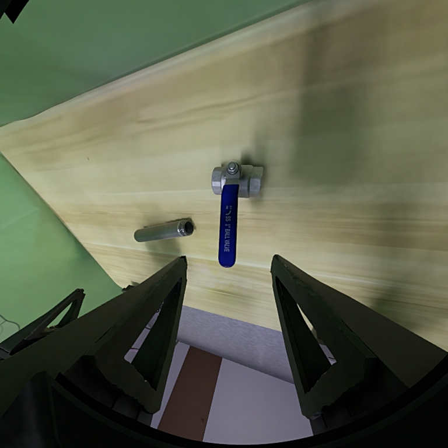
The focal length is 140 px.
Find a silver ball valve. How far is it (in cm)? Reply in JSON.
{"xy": [242, 185], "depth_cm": 17.4}
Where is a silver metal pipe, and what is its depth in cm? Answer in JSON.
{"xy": [160, 230], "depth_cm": 29.2}
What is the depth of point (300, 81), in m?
0.142
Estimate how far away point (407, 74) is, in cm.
12.2
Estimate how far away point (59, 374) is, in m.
0.010
